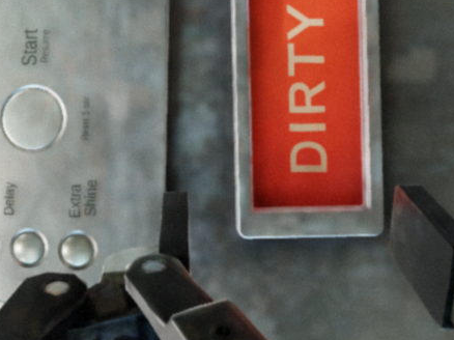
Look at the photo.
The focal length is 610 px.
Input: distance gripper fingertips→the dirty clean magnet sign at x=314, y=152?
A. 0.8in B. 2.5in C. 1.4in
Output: C
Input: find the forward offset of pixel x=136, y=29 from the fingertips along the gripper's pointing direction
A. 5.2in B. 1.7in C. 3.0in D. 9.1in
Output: B
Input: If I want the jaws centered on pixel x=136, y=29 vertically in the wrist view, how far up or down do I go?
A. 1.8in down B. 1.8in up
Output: B
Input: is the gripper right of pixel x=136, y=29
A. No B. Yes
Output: B
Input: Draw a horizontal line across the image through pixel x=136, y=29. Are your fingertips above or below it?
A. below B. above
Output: A
